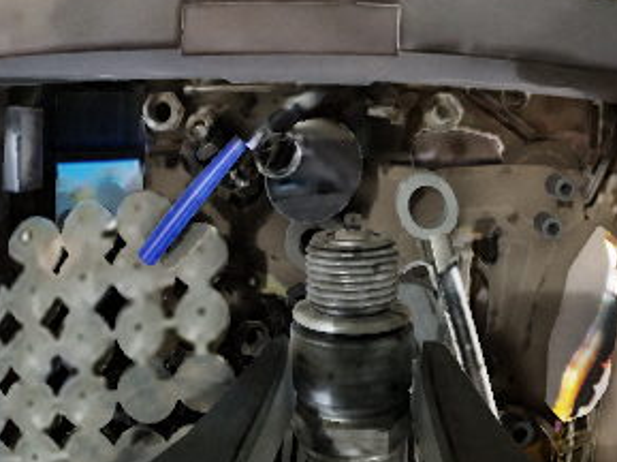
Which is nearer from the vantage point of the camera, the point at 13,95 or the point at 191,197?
the point at 191,197

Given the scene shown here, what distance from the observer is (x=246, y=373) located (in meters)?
0.085

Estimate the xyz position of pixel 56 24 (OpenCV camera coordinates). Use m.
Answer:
(-0.067, -0.054, 0.137)

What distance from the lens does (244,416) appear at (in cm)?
7.1

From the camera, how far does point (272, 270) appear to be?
0.782 ft

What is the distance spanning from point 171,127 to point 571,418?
0.217 m

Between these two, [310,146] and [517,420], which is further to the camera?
[517,420]

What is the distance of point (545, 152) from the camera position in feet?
0.743

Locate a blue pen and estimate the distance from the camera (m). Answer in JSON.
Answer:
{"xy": [178, 223], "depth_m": 0.189}

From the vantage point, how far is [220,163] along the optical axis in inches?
7.41

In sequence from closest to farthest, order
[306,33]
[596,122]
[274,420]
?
[274,420] → [306,33] → [596,122]

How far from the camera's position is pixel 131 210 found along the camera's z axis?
8.07 inches

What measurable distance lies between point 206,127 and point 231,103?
16 mm

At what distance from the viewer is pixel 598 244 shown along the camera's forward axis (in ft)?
0.747

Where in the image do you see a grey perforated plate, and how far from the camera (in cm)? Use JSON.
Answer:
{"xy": [201, 262], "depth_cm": 20.4}

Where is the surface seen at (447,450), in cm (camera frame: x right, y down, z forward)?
(1.6, 2.6, 6.2)

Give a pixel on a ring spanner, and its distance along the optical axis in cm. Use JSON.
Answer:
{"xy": [447, 276], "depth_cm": 22.0}

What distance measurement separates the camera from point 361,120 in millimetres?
227

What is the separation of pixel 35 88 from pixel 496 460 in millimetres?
236

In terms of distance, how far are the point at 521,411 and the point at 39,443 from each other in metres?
0.205
